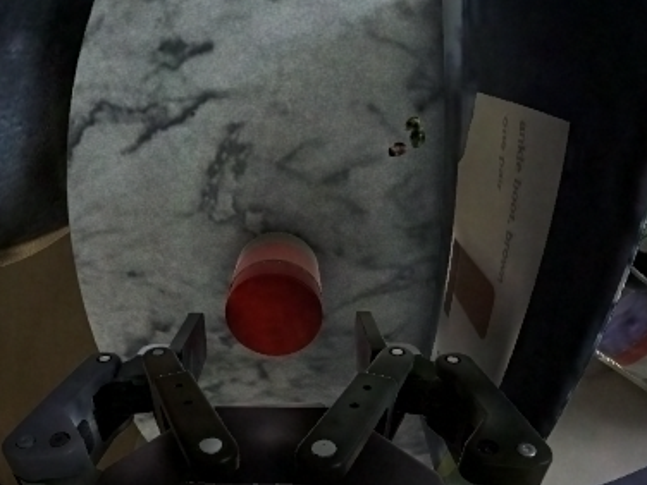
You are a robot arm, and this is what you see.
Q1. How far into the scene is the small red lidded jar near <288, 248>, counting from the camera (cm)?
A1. 19.0 centimetres

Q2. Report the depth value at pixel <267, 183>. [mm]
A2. 201 millimetres

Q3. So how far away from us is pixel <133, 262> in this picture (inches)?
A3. 8.4 inches

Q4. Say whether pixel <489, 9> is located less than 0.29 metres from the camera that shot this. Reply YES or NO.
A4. YES

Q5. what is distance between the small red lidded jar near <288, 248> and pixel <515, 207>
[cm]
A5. 10.5 centimetres

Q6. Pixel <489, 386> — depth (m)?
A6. 0.108 metres

